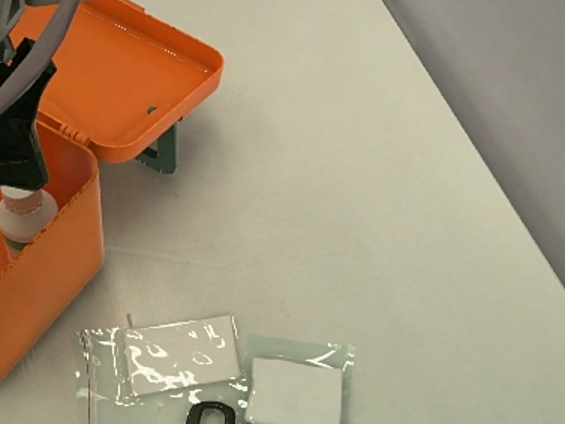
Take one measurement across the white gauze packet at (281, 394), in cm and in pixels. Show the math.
Physical span ≈ 8.4 cm
Opposite edges: (240, 390), (350, 401)
Span in pixels = sqrt((350 - 240)^2 + (401 - 390)^2) = 111 px
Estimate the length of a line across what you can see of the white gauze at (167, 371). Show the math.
Physical span ≈ 12.3 cm
Opposite edges: (76, 383), (241, 363)
Span in pixels = sqrt((241 - 76)^2 + (383 - 363)^2) = 166 px
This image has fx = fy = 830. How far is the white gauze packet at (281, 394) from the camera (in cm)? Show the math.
Distance from the camera = focal length * physical span / span in pixels = 830 * 8.4 / 111 = 62.8 cm
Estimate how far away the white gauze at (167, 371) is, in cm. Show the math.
Distance from the camera = focal length * physical span / span in pixels = 830 * 12.3 / 166 = 61.5 cm
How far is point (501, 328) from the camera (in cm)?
67.8
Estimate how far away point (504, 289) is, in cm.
70.0
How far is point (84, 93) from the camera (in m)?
0.666
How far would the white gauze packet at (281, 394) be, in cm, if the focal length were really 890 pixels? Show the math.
Distance from the camera = focal length * physical span / span in pixels = 890 * 8.4 / 111 = 67.4 cm
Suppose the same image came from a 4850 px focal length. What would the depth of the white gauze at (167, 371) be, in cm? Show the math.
Distance from the camera = focal length * physical span / span in pixels = 4850 * 12.3 / 166 = 359.4 cm
